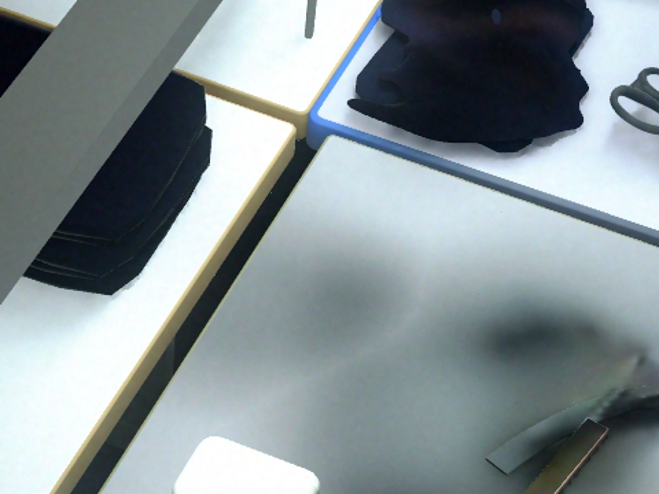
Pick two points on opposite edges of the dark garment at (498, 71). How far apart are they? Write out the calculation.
Actual size ≈ 21.3 cm
Edge pixels: (378, 71), (580, 71)
Apparent size = 580 − 378 = 202 px
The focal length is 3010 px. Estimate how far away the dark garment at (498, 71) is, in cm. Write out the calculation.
Distance = focal length × actual size / apparent size = 3010 × 21.3 / 202 = 317.4 cm
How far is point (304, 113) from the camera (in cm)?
305.0
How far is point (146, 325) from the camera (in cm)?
282.0
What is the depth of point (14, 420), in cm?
272.2
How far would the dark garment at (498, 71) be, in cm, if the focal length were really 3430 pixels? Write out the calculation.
Distance = focal length × actual size / apparent size = 3430 × 21.3 / 202 = 361.7 cm
